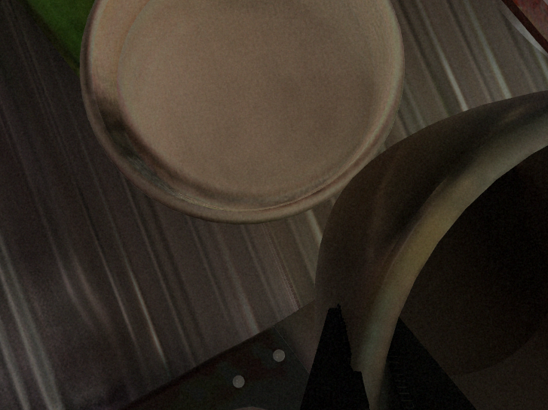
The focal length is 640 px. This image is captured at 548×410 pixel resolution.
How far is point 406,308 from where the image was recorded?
0.517ft

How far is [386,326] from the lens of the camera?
6.4cm

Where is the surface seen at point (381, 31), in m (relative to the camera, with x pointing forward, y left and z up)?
(0.226, -0.038, 0.062)

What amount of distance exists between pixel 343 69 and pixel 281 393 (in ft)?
0.545

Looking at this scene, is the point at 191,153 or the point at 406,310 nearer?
the point at 406,310

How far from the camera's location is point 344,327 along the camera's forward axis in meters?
0.073

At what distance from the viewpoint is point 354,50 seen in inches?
9.58

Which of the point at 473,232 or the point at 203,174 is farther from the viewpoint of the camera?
the point at 203,174

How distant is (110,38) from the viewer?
0.232 m

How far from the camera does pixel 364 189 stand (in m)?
0.096

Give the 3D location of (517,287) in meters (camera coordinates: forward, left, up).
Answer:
(0.158, -0.060, -0.020)

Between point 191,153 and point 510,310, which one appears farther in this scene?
point 191,153

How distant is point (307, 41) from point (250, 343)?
0.157 m

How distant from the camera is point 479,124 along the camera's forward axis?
0.076 m

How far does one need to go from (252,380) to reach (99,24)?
0.186 metres

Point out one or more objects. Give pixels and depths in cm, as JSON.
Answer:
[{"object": "cream-white container", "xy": [241, 66], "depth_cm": 24.3}]

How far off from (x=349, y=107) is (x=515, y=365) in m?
0.118

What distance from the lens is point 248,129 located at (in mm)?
241
